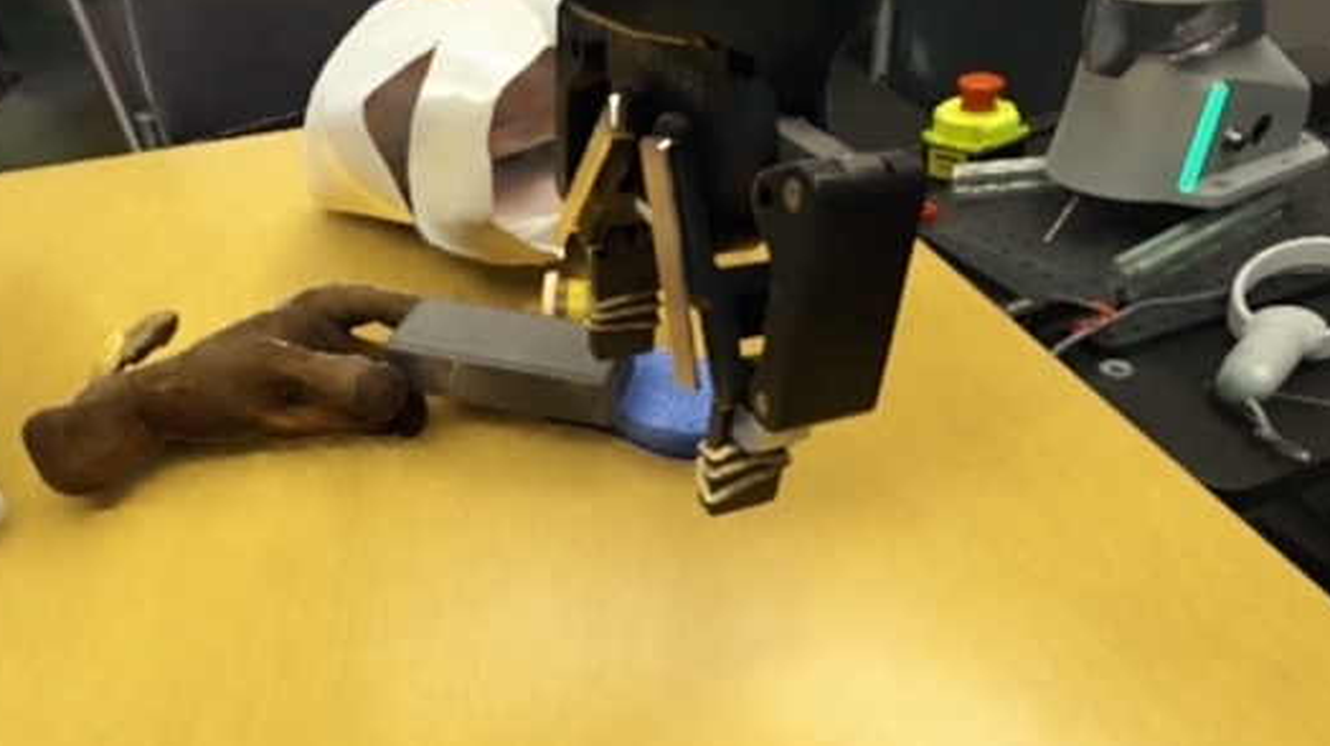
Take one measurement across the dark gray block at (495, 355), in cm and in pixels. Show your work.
Physical span ≈ 12.9 cm
Edge pixels: (390, 336), (631, 380)
Apparent span = sqrt((631 - 390)^2 + (380 - 336)^2) = 245 px
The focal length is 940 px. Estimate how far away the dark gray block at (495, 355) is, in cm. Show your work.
Depth = focal length * physical span / apparent span = 940 * 12.9 / 245 = 49.5 cm
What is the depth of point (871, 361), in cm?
20.5
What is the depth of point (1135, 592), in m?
0.394
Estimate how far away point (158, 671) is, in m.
0.400
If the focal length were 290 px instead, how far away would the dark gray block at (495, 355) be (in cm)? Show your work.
Depth = focal length * physical span / apparent span = 290 * 12.9 / 245 = 15.3 cm
